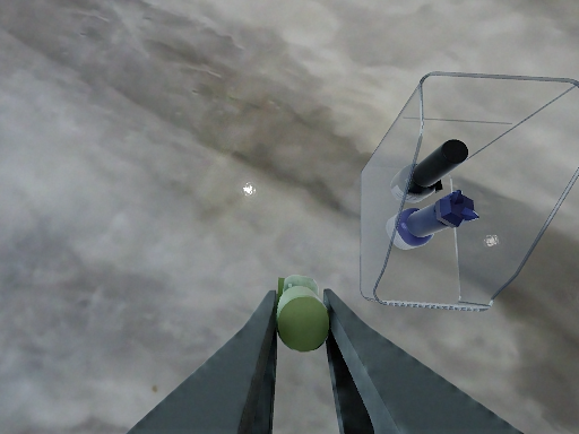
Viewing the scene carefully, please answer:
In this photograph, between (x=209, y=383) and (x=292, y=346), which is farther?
(x=292, y=346)

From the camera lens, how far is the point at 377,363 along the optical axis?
0.194 feet

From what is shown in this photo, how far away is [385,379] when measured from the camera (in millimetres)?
54

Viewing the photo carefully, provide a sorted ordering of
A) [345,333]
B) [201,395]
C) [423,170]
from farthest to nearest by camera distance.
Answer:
[423,170] → [345,333] → [201,395]

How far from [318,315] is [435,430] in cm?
4.9

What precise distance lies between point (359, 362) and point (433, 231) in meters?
0.155

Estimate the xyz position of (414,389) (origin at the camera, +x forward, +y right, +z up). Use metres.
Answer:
(0.051, 0.024, -0.033)

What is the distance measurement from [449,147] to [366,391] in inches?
6.91

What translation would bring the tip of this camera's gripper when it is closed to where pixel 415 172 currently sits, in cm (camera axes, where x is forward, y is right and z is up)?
(10.2, 9.8, 7.2)

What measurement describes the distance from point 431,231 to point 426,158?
0.055 m

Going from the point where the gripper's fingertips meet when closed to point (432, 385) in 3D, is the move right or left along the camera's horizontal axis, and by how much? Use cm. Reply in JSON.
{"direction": "right", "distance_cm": 2.3}

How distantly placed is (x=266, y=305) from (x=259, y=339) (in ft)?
0.075

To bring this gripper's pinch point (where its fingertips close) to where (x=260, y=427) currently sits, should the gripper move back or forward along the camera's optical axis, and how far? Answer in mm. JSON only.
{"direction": "back", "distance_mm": 33}

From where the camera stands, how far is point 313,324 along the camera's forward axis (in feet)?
0.291

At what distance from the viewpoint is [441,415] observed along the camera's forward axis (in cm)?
4.4

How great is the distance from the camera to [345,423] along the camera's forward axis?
0.082 m

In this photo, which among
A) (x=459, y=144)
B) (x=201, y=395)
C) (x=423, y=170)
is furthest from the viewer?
(x=423, y=170)

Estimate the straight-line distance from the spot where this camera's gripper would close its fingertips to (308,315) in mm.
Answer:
26

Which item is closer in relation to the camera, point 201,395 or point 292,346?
point 201,395

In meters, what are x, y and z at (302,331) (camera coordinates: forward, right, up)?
(0.088, 0.004, -0.038)

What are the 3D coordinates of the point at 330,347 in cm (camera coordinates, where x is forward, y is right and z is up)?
(9.8, 1.5, -4.8)

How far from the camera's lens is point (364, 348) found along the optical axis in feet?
0.213

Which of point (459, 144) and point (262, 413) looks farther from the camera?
point (459, 144)

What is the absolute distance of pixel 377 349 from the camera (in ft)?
0.211

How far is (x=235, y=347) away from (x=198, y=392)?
0.053 ft

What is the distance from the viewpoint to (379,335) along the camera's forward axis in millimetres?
71

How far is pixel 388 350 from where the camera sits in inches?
2.51
